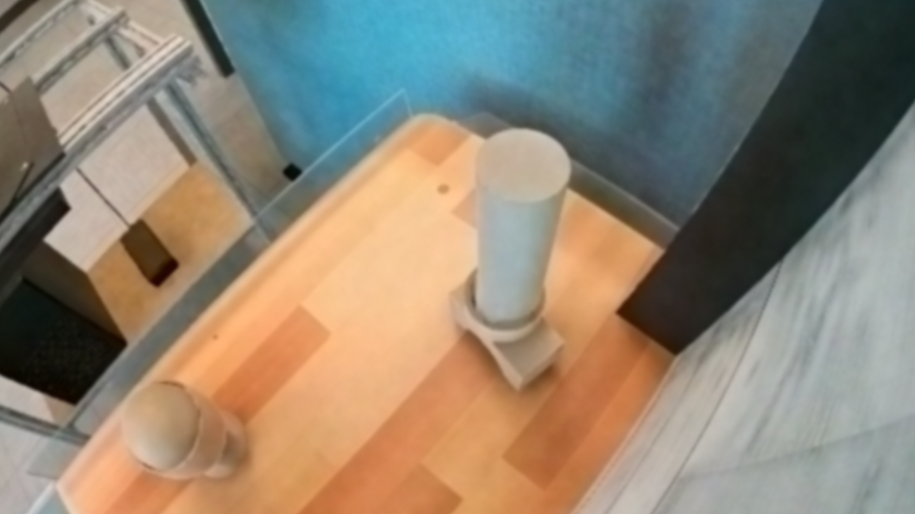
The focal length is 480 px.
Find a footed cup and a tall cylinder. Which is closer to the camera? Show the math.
Footed cup: at (230, 448), depth ≈ 24.4 cm
Tall cylinder: at (537, 193), depth ≈ 13.2 cm
Comparison: 13.2 < 24.4
Closer to the camera: tall cylinder
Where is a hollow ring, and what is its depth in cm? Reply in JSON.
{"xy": [526, 327], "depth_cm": 22.3}
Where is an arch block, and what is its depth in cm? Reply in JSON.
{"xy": [519, 360], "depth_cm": 22.9}
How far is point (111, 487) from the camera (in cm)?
24.7
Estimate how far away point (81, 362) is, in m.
0.64
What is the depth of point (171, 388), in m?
0.20
